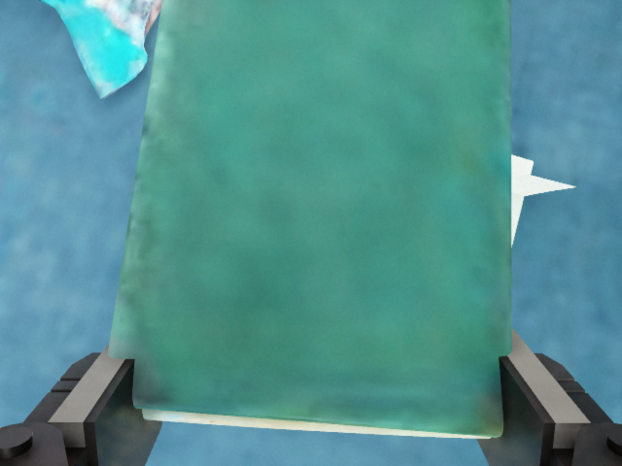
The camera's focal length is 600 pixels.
1. How far is pixel 443,271 from me, looking through this camera, in inches? Tell me briefly.
Somewhere near 4.3 inches.
2. how much behind pixel 538,459 is pixel 414,110
Use inches. Tell me briefly.
Looks like 1.2 inches.
3. depth from camera for pixel 307,321
Use inches. Tell me briefly.
4.2 inches.
4. Check whether the distance from the camera to pixel 343,325 exceeds 2 inches. (Y/N)
Y.
5. Judging from the image, how far is pixel 307,321 from pixel 240,338, in inches? Tell me briefly.
Somewhere around 0.5 inches.
